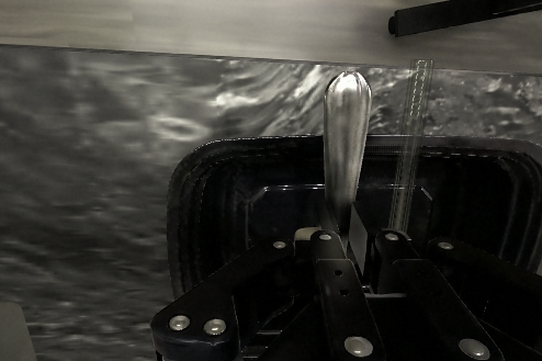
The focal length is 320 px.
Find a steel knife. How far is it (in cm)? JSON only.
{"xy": [347, 90], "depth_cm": 14.3}
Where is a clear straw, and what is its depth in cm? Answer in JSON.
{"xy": [402, 214], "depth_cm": 17.3}
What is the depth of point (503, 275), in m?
0.10
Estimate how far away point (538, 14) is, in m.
1.01
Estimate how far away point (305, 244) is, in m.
0.13
